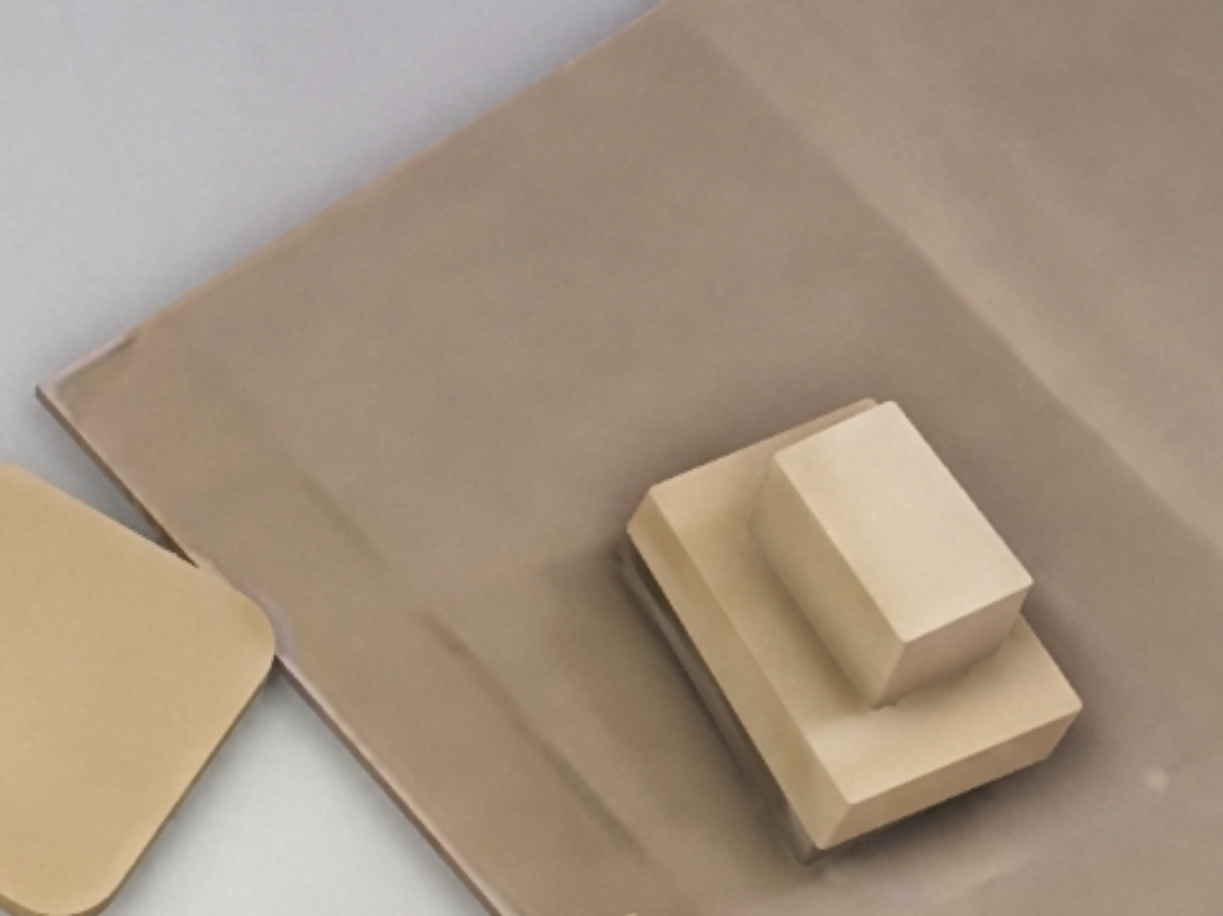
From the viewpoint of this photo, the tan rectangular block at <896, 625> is 633 millimeters away.
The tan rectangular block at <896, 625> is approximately 26 millimeters in width.
